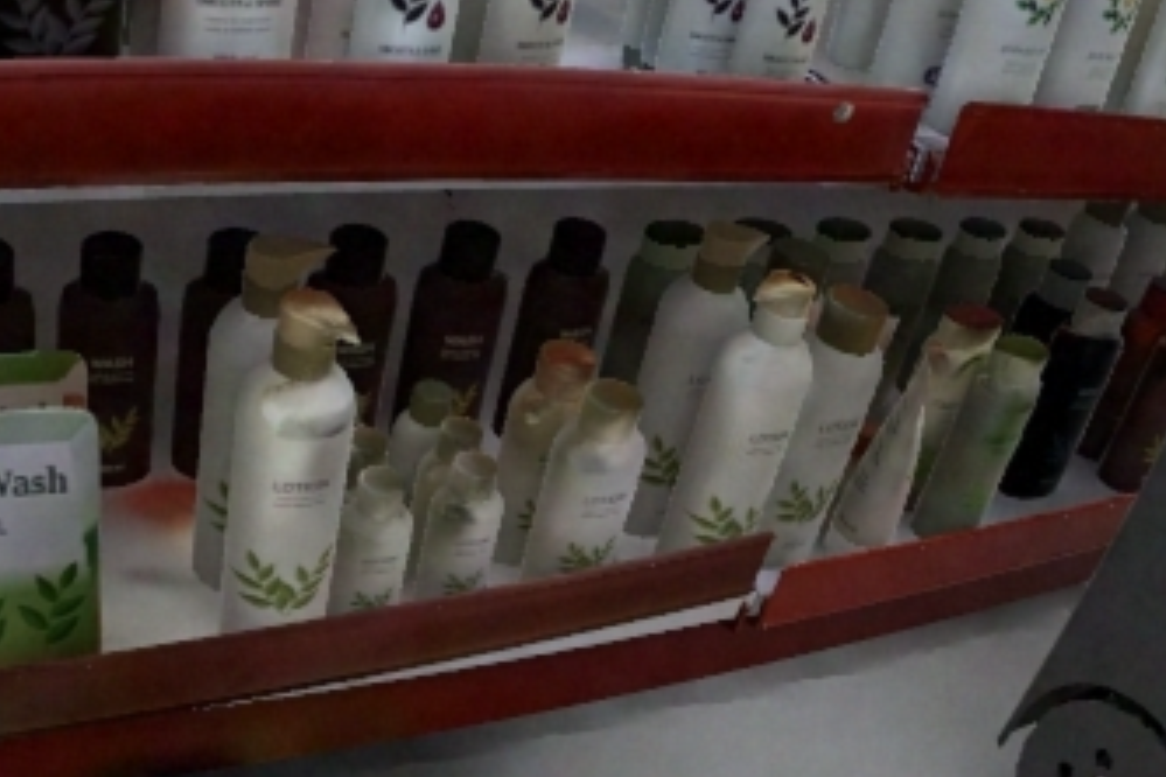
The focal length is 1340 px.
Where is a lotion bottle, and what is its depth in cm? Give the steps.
Pixel: (274, 551)
Endpoints: (265, 625), (297, 238)
Size in pixels = √((297 − 265)² + (625 − 238)²) = 388 px
Physical size ≈ 19.5 cm
Distance = focal length × physical size / size in pixels = 1340 × 19.5 / 388 = 67.3 cm
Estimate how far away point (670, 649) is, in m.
0.84
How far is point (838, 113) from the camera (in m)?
0.62
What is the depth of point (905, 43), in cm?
68.7
